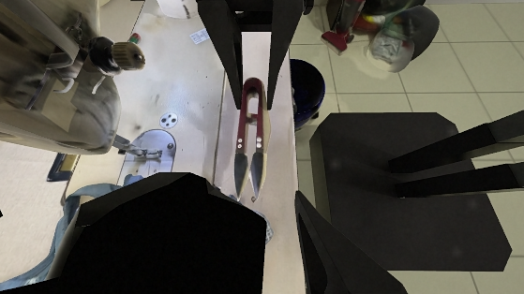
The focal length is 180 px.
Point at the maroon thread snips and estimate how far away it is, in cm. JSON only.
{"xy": [262, 134], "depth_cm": 15.0}
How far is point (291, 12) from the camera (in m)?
0.114
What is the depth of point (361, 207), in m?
0.660
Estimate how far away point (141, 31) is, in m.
0.318
